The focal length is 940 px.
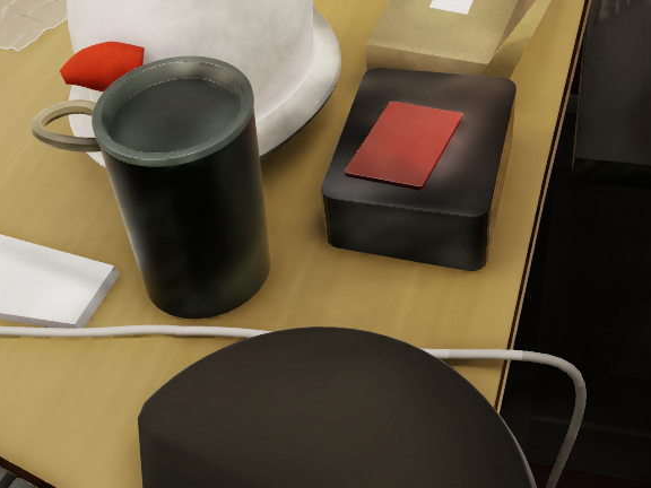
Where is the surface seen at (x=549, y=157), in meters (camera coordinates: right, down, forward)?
(0.151, -0.058, 0.642)

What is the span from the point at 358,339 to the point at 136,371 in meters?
0.130

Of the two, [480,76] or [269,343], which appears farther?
[480,76]

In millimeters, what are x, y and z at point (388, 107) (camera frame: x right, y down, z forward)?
(38, -83, 574)

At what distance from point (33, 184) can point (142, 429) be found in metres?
0.249

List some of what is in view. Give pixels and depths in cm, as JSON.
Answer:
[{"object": "black box", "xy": [468, 255], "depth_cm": 53.2}, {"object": "black cylindrical cup", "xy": [164, 194], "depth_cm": 45.8}]

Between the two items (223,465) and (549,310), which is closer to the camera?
(223,465)

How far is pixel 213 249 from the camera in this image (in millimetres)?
492

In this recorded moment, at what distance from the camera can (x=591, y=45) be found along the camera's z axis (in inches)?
28.66

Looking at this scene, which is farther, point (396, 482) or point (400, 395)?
point (400, 395)

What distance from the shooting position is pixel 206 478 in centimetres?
41.2

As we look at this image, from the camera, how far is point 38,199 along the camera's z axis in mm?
609

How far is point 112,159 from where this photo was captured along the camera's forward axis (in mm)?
453

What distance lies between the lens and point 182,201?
1.516 feet

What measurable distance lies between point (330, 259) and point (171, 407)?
0.500 ft

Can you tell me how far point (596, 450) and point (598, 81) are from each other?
746mm

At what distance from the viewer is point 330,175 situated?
0.544 m

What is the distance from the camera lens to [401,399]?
1.423 ft
